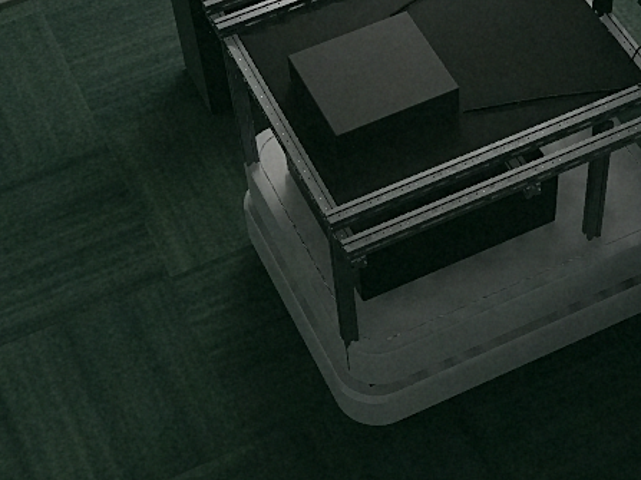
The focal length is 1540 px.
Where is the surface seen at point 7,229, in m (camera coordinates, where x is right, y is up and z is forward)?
(-0.770, 0.025, 3.828)

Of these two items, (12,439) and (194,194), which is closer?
(12,439)

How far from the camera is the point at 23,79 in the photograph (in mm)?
4117

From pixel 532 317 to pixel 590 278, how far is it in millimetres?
148

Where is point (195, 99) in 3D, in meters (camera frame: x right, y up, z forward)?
(-0.326, 0.368, 4.031)

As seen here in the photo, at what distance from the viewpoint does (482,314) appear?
3.175 m

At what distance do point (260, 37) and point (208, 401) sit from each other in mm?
881

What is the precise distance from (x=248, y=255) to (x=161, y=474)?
603mm

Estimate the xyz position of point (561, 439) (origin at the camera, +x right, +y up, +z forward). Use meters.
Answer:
(0.531, -0.439, 3.373)

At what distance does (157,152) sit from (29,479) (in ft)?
3.068

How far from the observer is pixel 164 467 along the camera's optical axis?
11.192 ft

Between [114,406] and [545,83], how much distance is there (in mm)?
1255

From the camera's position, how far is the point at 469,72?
3.004 metres

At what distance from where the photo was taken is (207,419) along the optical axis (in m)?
3.474

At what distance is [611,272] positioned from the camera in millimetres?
3275

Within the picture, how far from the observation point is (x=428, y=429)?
11.201ft

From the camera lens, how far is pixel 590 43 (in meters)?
3.024

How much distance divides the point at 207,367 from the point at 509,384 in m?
0.694

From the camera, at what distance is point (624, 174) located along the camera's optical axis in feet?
10.977
